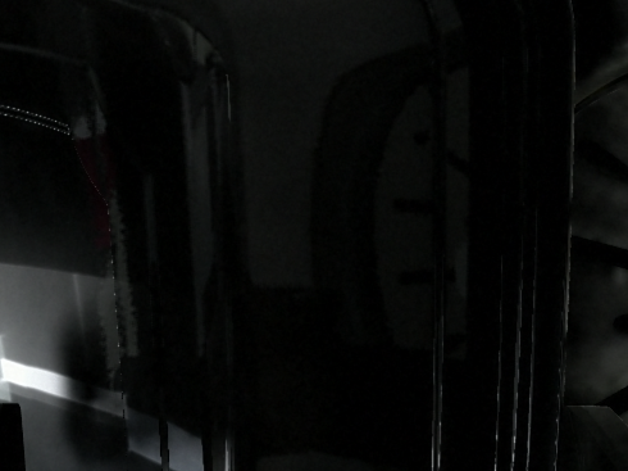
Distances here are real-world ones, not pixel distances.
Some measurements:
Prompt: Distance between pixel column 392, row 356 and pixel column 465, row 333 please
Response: Pixel column 392, row 356 and pixel column 465, row 333 are 0.5in apart.

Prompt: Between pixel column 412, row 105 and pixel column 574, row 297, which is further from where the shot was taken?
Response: Between pixel column 412, row 105 and pixel column 574, row 297, the one that lies farther from the camera is pixel column 574, row 297.

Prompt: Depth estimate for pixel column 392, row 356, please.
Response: From the lens, pixel column 392, row 356 is about 5.5in away.

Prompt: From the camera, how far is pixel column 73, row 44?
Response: Seen from the camera, pixel column 73, row 44 lies at a depth of 5.2in.

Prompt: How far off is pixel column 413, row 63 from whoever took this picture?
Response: From where the picture was taken, pixel column 413, row 63 is about 5.2in away.

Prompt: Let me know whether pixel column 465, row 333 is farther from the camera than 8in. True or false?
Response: False.

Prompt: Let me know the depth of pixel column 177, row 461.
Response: Measured from the camera, pixel column 177, row 461 is 5.3in away.

